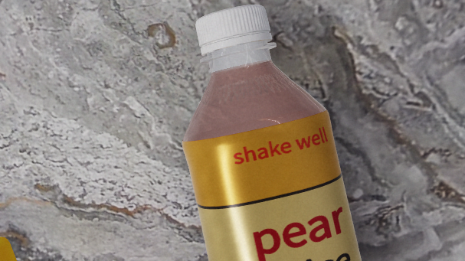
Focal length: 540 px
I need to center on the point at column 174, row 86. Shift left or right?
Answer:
left
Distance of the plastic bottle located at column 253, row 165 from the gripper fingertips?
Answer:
approximately 10.5 centimeters
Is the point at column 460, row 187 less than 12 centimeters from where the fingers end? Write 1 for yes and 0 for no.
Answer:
0
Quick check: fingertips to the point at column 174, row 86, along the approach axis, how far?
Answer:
approximately 16.0 centimeters
